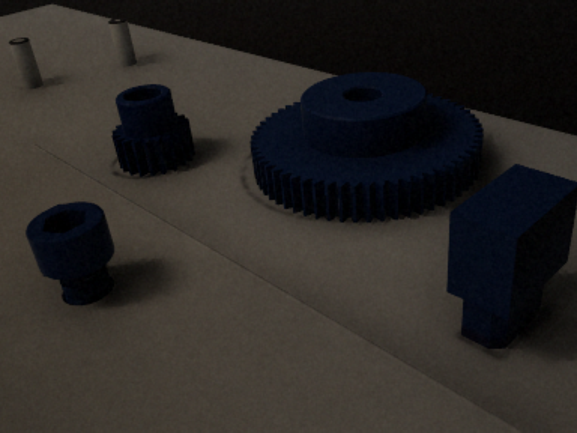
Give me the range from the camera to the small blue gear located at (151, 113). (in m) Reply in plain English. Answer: Close to 0.175 meters.
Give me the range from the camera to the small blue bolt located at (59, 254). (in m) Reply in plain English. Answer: Close to 0.104 meters.
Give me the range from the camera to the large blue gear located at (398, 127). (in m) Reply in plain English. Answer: Close to 0.154 meters.
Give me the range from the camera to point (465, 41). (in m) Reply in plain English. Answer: Close to 0.278 meters.
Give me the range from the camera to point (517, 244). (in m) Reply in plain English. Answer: Close to 0.093 meters.
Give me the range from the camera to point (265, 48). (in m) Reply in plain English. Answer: Close to 0.296 meters.
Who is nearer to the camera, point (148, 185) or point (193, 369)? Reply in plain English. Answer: point (193, 369)
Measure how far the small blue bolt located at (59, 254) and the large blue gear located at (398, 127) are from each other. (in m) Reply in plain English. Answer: Roughly 0.086 meters in a straight line.
